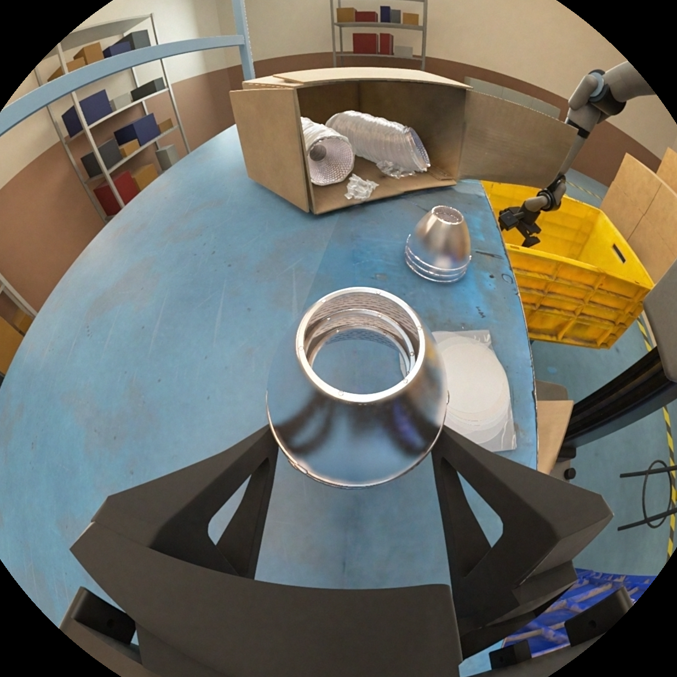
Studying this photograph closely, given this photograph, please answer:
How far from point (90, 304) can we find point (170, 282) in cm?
15.0

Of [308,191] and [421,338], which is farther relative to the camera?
[308,191]

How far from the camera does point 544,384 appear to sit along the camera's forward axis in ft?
2.682

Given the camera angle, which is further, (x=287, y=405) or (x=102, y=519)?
(x=287, y=405)

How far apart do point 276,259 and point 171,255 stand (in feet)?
0.526

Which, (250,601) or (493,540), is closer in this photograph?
(250,601)

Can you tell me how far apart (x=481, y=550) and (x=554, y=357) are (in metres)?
1.438

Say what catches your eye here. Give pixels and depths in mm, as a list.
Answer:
- stacked reflector (317,445): 70 mm

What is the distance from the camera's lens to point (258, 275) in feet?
0.927

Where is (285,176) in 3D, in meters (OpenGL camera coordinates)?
(-0.065, 0.201, -0.301)

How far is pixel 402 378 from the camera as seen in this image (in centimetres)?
21.5

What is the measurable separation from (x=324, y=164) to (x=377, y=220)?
13.5cm

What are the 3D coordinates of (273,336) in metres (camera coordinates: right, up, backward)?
(-0.057, 0.002, -0.241)

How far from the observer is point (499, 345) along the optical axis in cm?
22.7

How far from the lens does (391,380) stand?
215mm

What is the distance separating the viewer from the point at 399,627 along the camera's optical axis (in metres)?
0.022

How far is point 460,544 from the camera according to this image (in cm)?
7.1

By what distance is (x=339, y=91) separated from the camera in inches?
17.12
